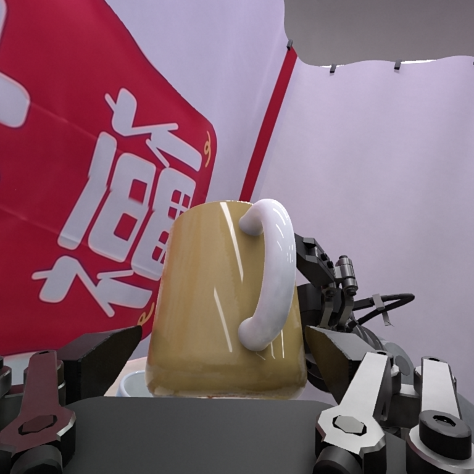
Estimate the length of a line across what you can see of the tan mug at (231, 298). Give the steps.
Actual size: about 7.5 cm
Edges: (158, 297), (298, 299)
Size in the image = sqrt((298 - 158)^2 + (299 - 297)^2) = 140 px
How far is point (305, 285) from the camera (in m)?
0.227
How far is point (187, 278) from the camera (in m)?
0.142
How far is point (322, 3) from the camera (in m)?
1.550
